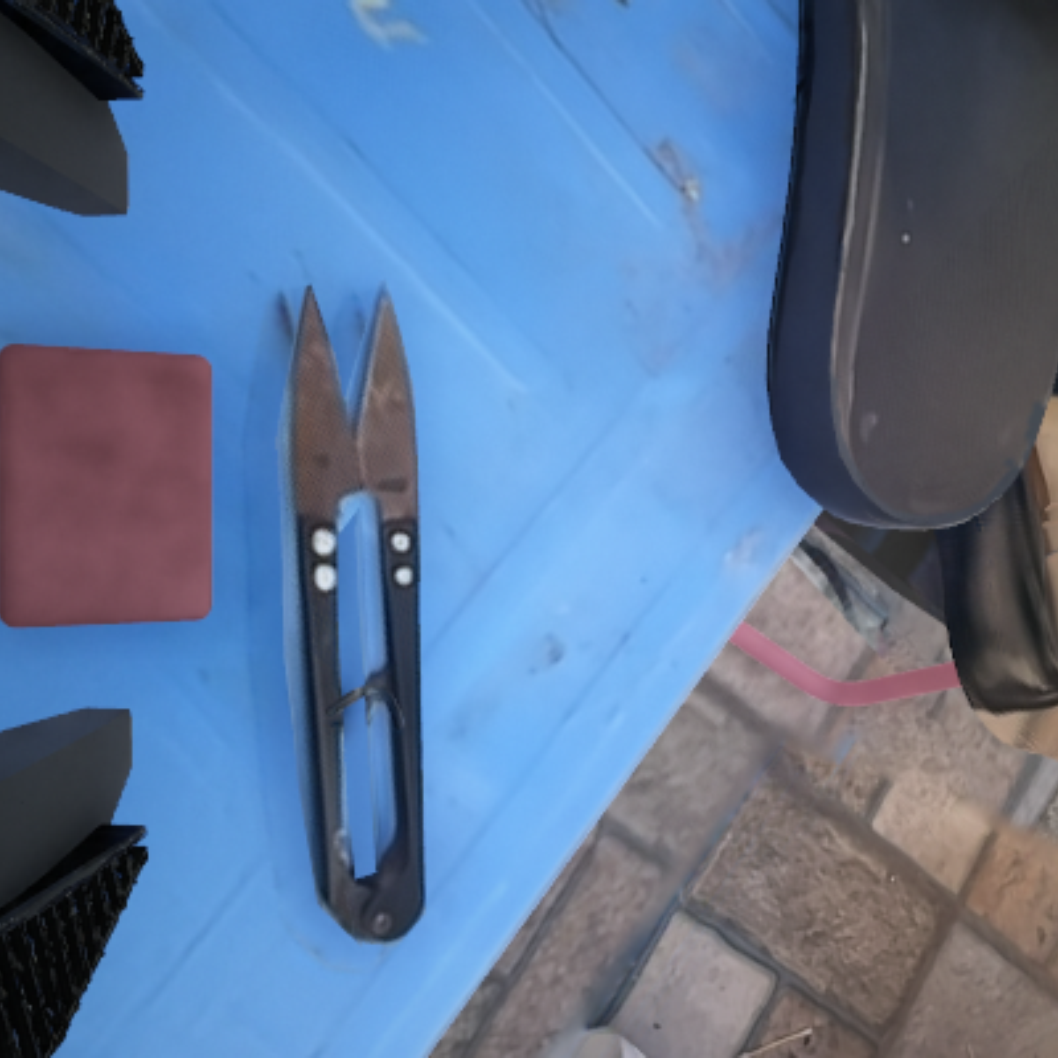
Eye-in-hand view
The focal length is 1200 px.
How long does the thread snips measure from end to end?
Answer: 11.7 cm
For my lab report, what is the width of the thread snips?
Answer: 3.0 cm
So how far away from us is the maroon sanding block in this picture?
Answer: 22.2 cm
